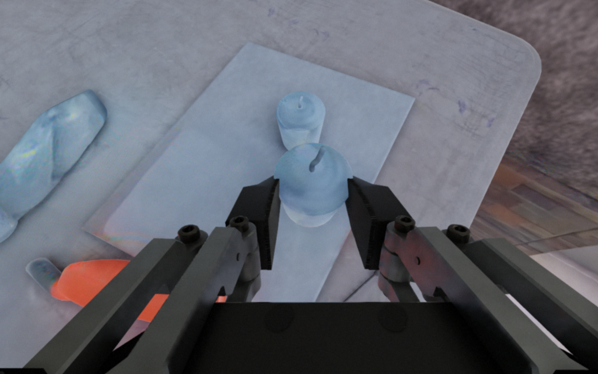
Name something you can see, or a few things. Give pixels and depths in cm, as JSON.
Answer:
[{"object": "blue candle", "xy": [319, 167], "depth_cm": 10.9}]

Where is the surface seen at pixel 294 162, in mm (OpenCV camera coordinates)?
(-2, -12, 115)

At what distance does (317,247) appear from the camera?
0.188 m

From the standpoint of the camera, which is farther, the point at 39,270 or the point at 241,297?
the point at 39,270

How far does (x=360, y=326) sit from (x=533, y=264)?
0.116ft

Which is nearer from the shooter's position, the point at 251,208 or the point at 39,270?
the point at 251,208

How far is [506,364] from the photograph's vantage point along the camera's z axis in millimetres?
34

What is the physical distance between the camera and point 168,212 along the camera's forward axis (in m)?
0.199

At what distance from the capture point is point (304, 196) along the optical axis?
4.33 inches

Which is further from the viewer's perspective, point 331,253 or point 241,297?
point 331,253

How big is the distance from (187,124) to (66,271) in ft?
0.477

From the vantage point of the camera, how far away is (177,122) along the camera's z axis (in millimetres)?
231

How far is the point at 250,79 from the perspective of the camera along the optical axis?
9.78 inches

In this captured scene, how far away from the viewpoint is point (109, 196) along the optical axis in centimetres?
20.5

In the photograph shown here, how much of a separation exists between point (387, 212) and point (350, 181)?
1.28 inches

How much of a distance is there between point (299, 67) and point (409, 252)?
0.791ft

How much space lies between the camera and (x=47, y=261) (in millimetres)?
184

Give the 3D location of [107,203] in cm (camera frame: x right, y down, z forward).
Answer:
(-16.0, 1.3, 20.3)
